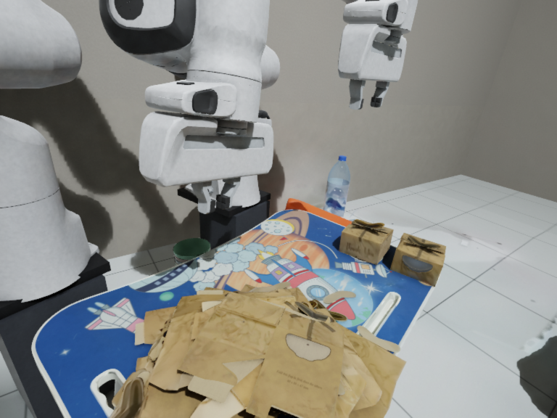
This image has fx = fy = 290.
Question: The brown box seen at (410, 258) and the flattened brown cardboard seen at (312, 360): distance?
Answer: 12.3 inches.

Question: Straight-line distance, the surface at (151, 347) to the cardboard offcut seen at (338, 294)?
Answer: 11.5 inches.

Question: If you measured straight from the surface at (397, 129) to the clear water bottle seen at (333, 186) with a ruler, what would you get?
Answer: 26.0 inches.

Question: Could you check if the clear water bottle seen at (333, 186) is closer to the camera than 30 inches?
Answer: No.

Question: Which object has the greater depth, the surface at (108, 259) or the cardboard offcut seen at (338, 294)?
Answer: The surface at (108, 259).

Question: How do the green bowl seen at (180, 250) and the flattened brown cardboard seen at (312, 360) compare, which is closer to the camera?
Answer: The flattened brown cardboard.

